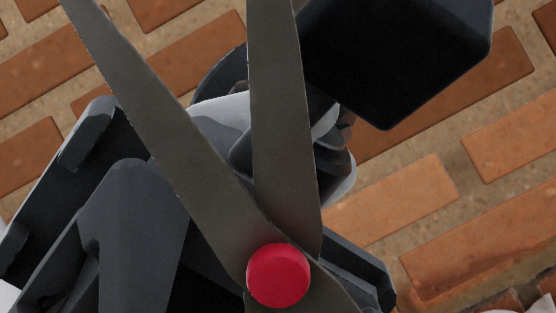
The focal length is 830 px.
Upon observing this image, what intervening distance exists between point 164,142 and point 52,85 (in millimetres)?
759

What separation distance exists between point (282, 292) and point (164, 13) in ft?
2.398

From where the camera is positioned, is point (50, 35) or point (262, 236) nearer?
point (262, 236)

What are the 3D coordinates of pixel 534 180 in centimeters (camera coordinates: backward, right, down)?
(-80.2, 24.1, 2.3)

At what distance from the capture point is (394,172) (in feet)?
2.675

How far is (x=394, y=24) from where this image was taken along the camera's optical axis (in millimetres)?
200

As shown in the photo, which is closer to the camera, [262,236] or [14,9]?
[262,236]

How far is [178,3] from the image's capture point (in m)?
0.827

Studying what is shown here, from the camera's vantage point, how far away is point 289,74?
0.118 m

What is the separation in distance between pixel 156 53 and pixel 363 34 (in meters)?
0.648

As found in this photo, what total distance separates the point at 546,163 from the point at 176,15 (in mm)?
385

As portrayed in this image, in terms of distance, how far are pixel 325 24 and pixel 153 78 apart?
96 mm

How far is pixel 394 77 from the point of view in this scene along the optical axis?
0.696 feet

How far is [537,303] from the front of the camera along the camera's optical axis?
79.2 cm

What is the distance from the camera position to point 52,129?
84.5 cm

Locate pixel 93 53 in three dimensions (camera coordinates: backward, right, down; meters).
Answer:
(-0.114, -0.025, -0.014)

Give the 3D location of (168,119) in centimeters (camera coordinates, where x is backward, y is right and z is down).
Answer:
(-11.8, -1.6, -0.5)

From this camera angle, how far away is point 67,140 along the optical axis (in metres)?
0.217

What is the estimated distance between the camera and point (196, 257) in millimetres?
212

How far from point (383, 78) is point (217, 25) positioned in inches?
24.67
